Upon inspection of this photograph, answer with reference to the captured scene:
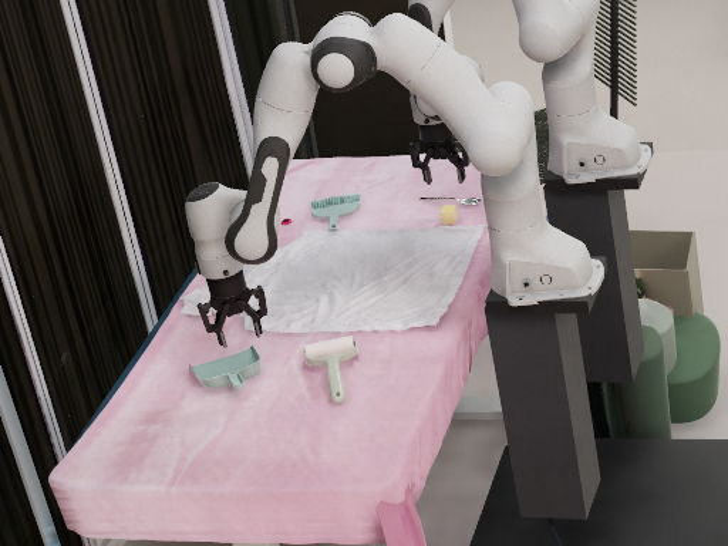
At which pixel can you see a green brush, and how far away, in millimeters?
[332, 212], 4474 millimeters

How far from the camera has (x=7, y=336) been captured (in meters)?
4.162

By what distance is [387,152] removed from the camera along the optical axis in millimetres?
5586

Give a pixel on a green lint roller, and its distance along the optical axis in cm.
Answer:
(326, 353), 387.7 cm

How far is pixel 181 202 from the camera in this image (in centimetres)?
478.5

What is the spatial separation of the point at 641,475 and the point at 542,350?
2.508 feet

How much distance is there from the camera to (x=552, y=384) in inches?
146.04

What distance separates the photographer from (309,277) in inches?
166.58

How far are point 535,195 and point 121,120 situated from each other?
1364mm

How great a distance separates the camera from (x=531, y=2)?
3.856 meters

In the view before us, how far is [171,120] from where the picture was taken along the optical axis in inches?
185.38

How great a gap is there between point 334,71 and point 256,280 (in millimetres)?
945

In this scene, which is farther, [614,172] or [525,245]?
[614,172]

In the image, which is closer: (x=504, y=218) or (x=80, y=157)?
(x=504, y=218)

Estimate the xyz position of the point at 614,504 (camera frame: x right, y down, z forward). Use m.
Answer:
(0.563, 0.519, 4.236)

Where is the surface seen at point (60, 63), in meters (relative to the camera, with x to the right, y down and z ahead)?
(-0.697, -0.482, 4.334)

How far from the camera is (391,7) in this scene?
17.763ft

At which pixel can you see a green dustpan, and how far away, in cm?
[213,370], 395.5 cm

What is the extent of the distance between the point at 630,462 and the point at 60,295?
137.4cm

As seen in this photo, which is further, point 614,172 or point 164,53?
point 164,53
